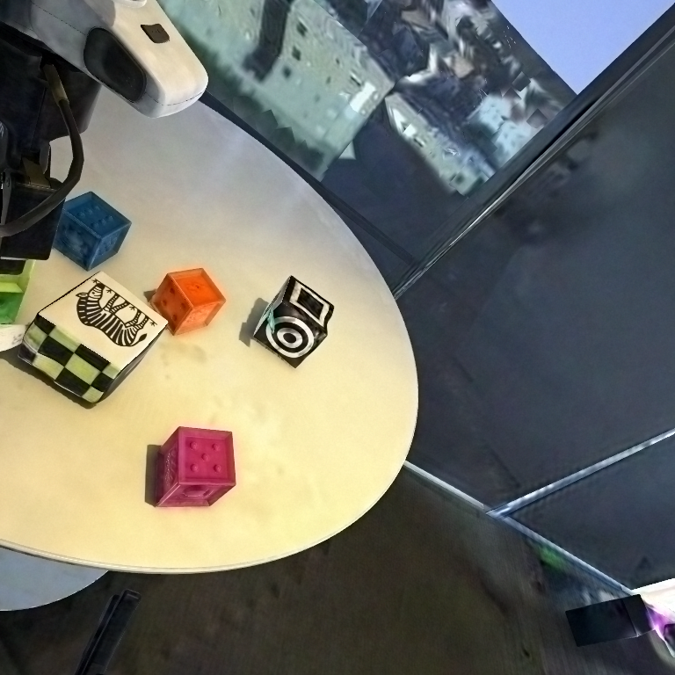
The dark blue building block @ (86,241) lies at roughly 47.0 centimeters from the camera.
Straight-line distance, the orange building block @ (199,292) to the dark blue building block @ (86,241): 12.9 centimeters.
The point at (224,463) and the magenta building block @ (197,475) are 2.9 centimeters apart.
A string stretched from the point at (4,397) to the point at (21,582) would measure 107.4 centimeters.
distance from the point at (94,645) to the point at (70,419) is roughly 21.3 centimeters
